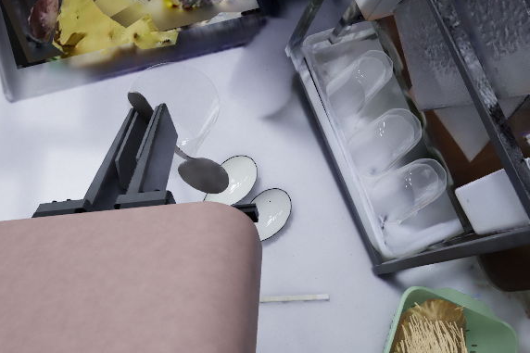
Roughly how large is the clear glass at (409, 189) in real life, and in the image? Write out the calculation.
Real size ≈ 8.6 cm
Edge pixels: (373, 208), (445, 172)
Size in pixels = √((445 − 373)² + (208 − 172)²) = 80 px
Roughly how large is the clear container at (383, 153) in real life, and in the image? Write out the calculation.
Real size ≈ 8.2 cm
Edge pixels: (354, 163), (418, 119)
Size in pixels = √((418 − 354)² + (163 − 119)²) = 78 px
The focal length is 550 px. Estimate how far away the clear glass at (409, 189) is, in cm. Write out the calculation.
Depth = focal length × real size / size in pixels = 550 × 8.6 / 80 = 59.1 cm
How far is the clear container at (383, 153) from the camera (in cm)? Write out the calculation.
Depth = focal length × real size / size in pixels = 550 × 8.2 / 78 = 57.8 cm
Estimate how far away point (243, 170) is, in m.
0.60
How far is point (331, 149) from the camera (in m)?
0.61
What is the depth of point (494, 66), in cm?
35.8
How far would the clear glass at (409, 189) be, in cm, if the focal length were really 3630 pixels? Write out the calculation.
Depth = focal length × real size / size in pixels = 3630 × 8.6 / 80 = 390.2 cm
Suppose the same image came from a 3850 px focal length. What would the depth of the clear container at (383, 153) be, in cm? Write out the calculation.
Depth = focal length × real size / size in pixels = 3850 × 8.2 / 78 = 404.7 cm
